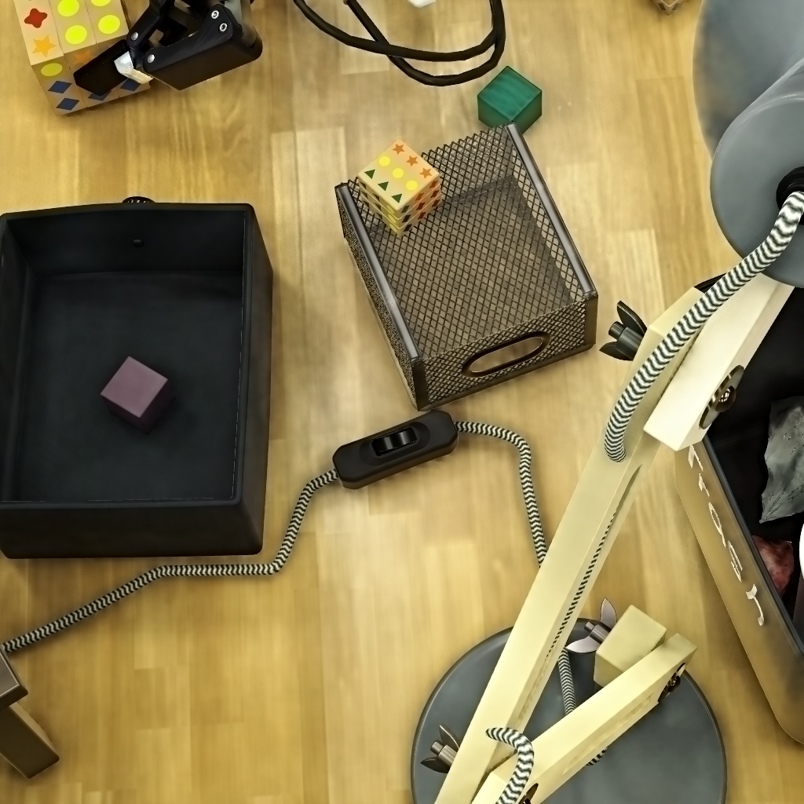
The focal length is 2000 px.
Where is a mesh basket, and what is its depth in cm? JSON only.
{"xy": [450, 272], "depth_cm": 99.6}
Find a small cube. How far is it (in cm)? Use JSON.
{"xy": [402, 191], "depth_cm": 98.0}
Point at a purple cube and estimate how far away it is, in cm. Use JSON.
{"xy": [133, 390], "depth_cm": 100.9}
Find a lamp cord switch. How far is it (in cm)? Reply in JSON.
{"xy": [388, 447], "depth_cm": 100.2}
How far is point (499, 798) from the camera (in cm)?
67.3
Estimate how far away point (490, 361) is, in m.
1.041
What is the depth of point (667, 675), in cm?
87.7
